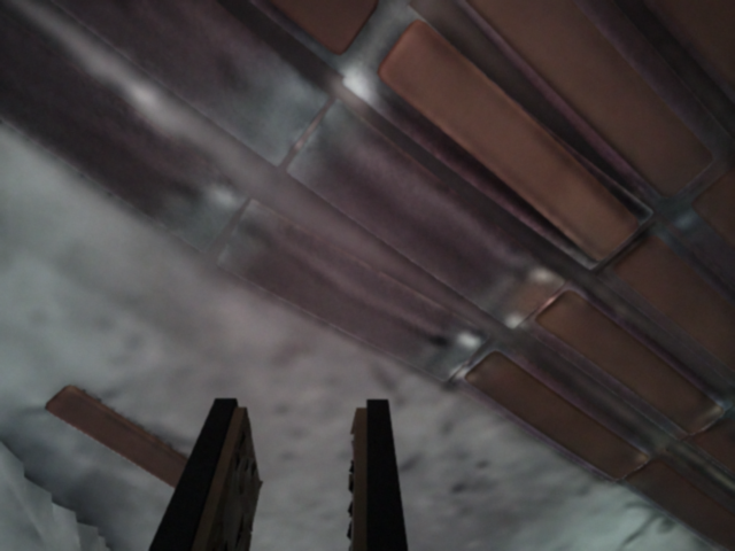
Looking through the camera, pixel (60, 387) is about 131 mm away.
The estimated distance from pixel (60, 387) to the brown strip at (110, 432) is 18 mm.
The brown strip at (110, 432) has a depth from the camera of 137 mm.
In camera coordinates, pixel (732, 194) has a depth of 103 mm.
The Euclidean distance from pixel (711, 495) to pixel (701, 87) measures 129 mm.
